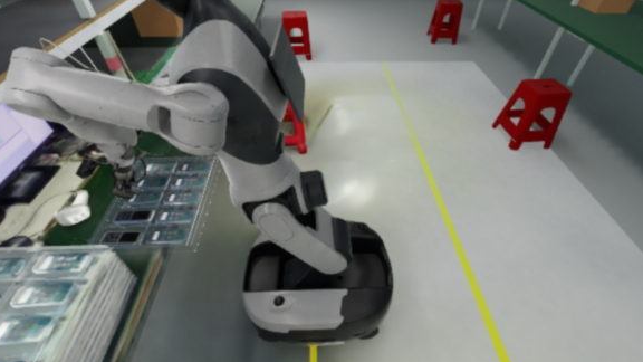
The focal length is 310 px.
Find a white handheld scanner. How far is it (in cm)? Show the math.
Pixel: (73, 216)
Edges: (62, 224), (88, 198)
Apparent span = sqrt((88 - 62)**2 + (224 - 198)**2) = 37 px
Real span ~ 12.3 cm
Distance from the camera = focal length * real span / apparent span = 310 * 12.3 / 37 = 103.1 cm
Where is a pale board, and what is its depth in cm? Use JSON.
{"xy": [67, 171], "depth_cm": 122.9}
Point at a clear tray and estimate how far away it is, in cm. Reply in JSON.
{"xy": [201, 213], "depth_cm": 106.9}
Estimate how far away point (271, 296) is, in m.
1.366
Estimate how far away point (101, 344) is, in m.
0.767
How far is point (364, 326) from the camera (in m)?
1.357
